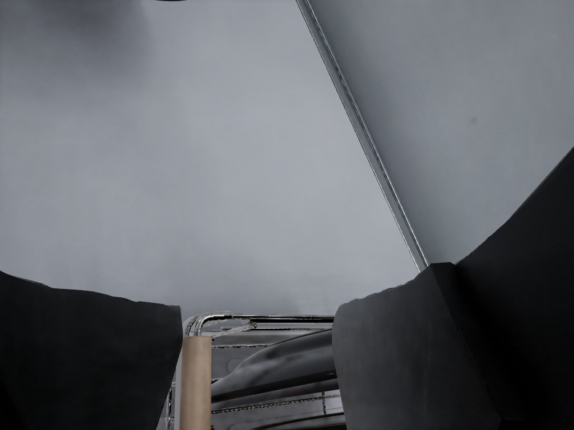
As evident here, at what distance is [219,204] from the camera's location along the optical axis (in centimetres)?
45.3

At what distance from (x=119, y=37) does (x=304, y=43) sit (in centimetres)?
31.2

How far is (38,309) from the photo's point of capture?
0.045 metres

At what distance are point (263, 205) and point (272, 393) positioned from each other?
225mm

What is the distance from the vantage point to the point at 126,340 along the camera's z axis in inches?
2.73

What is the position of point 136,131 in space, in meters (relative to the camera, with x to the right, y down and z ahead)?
(-0.162, -0.089, 0.421)

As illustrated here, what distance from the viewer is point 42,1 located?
0.405 meters

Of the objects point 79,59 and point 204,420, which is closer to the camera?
point 204,420

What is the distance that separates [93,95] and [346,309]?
0.412m

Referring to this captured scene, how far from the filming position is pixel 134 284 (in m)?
0.370

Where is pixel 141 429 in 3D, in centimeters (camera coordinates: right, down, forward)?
(-2.9, 4.3, 7.8)

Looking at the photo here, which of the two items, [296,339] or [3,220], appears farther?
[3,220]

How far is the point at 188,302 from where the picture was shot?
394 millimetres

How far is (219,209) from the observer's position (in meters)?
0.451

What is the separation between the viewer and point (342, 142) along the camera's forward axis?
2.054 feet

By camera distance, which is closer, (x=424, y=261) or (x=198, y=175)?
(x=198, y=175)
